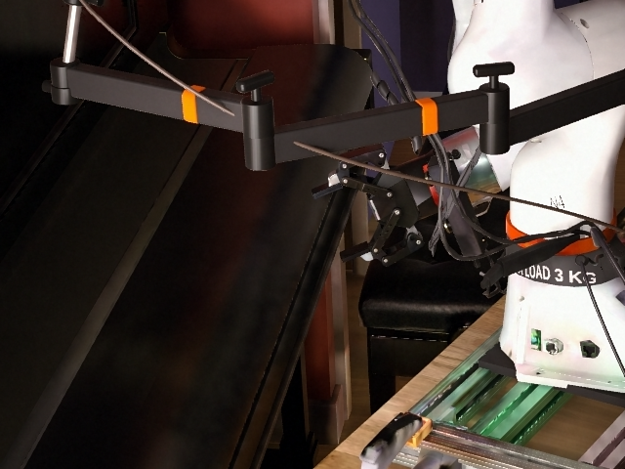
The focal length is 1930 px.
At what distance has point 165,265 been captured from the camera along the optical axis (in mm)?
2277

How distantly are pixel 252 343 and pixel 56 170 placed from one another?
46.4 centimetres

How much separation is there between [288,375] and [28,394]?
38.9 centimetres

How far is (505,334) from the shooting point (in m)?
2.130

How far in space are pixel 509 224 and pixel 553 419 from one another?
216 millimetres

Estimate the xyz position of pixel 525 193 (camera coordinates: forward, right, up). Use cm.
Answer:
(203.1, 22.5, 4.3)

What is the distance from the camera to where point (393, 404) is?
2.130 m

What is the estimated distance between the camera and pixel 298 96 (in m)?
2.747

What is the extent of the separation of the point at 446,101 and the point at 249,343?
66.9 cm

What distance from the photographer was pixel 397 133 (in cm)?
152.5

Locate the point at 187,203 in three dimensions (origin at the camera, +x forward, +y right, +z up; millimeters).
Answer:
(2437, -157, 39)

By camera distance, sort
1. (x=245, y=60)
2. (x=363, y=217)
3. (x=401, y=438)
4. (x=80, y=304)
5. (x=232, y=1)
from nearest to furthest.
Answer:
1. (x=401, y=438)
2. (x=80, y=304)
3. (x=245, y=60)
4. (x=232, y=1)
5. (x=363, y=217)

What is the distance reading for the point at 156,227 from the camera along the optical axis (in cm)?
239.2

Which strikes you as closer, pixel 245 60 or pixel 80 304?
pixel 80 304

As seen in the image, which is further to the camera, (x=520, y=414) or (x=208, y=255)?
(x=208, y=255)

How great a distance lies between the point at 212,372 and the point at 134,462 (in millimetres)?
198

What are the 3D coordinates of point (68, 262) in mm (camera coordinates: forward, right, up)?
(2356, -298, -34)

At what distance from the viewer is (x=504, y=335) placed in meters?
2.133

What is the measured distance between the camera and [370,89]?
2.918 meters

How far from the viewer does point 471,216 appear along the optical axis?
2.311m

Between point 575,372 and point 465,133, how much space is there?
41.3 cm

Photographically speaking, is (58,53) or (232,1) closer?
(58,53)

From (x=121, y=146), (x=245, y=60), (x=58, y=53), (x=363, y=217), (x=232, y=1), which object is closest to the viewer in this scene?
(x=58, y=53)
